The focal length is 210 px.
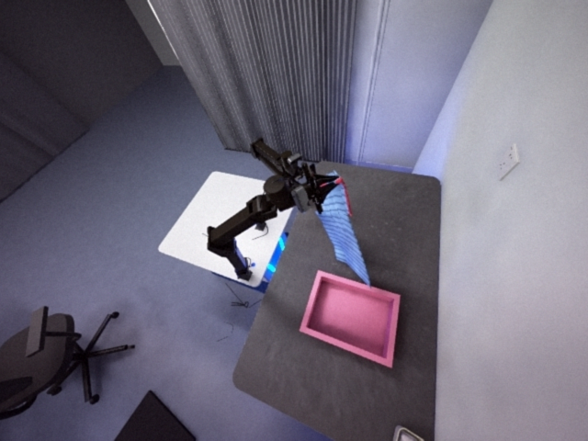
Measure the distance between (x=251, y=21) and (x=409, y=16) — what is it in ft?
3.504

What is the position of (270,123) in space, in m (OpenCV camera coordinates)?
(-0.252, -1.033, 2.241)

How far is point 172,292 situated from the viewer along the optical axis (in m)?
1.933

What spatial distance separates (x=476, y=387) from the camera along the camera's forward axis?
59.0cm

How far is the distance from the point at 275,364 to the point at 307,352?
14.8cm

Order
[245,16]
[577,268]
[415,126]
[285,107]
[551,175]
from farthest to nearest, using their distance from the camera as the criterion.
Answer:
[285,107] → [415,126] → [245,16] → [551,175] → [577,268]

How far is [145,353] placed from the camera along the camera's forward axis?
169.7 cm

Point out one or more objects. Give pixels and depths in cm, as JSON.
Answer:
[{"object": "tub", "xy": [363, 317], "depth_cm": 94.7}]

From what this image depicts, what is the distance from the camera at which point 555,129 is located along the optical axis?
20.91 inches

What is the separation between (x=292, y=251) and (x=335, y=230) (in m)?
0.329

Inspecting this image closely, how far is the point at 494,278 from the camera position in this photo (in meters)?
0.620

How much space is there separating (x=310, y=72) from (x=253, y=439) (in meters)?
2.654

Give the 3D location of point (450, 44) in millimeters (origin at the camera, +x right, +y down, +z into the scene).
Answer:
(989, -1110, 1326)

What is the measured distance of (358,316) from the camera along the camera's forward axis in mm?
951

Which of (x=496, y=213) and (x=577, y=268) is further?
(x=496, y=213)

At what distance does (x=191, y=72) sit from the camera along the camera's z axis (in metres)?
2.063

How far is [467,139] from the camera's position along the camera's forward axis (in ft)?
3.426
